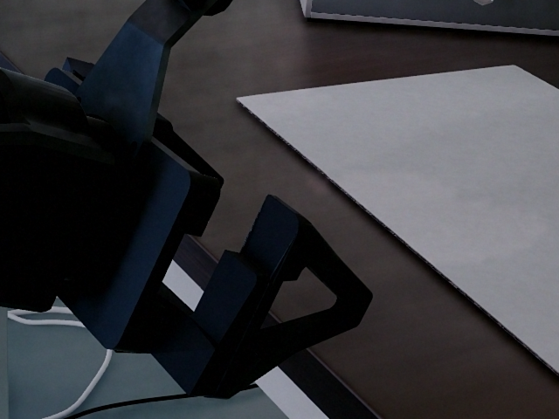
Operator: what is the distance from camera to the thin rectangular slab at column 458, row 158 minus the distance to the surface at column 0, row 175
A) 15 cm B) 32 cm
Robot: B
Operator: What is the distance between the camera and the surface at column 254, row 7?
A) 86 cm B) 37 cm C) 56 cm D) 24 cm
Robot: A
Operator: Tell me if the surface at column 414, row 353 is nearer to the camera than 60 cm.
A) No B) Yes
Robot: B
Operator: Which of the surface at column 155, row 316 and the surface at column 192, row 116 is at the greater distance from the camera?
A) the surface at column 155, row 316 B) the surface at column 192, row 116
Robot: B
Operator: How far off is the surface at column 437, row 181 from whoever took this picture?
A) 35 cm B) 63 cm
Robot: B
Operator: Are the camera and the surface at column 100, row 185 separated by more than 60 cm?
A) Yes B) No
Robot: B
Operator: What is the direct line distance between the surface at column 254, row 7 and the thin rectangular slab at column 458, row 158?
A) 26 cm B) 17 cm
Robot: A
